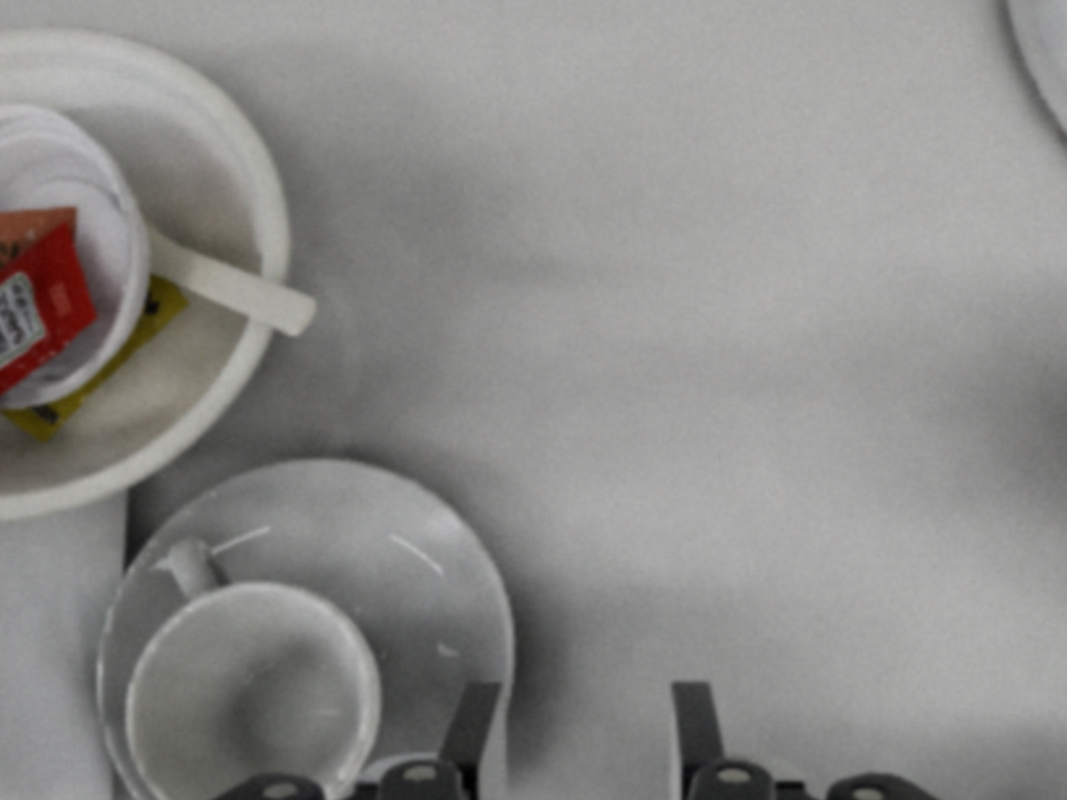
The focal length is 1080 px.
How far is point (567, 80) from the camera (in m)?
0.39
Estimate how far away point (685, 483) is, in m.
0.35
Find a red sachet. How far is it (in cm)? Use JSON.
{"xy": [22, 292], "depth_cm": 32.8}
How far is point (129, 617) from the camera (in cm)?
32.1
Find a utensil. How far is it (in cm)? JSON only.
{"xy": [294, 321], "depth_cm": 28.9}
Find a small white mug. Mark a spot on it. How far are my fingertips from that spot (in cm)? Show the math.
Where the fingertips would meet: at (588, 732), depth ≈ 20.3 cm
Small white mug: at (313, 664), depth ≈ 32.5 cm
Ahead = object depth − fingertip depth = 32.5 − 20.3 = 12.2 cm
Right of the fingertips ≈ -8.6 cm
Down from the fingertips ≈ 1.0 cm
Total distance = √(ahead² + right² + down²) = √(12.2² + (-8.6)² + 1.0²) = 15.0 cm
